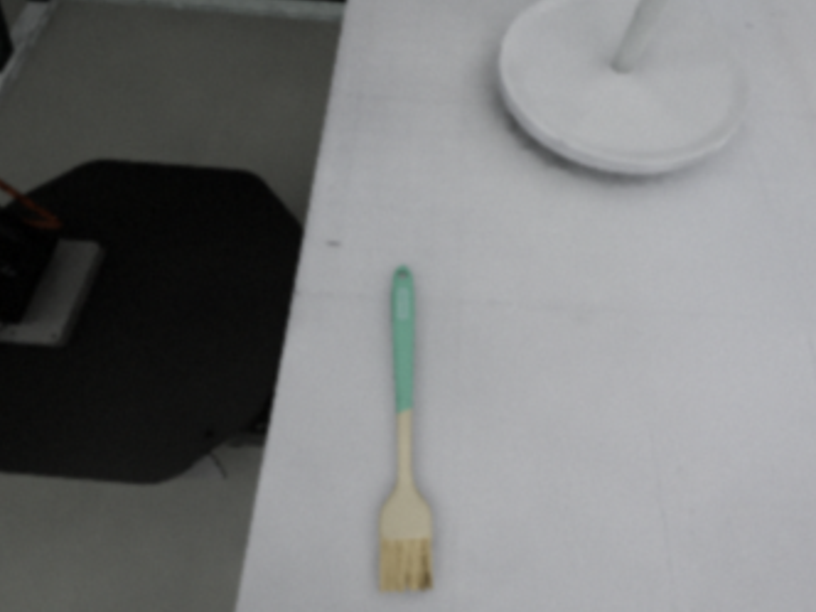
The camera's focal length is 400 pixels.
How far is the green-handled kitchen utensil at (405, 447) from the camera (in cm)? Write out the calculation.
Physical span ≈ 19.6 cm
Endpoints: (405, 268), (405, 584)
Span in pixels = 584 − 268 = 316 px
Distance from the camera = focal length × physical span / span in pixels = 400 × 19.6 / 316 = 24.8 cm
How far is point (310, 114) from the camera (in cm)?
117.0
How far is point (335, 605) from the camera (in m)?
0.222
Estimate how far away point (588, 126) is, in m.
0.311
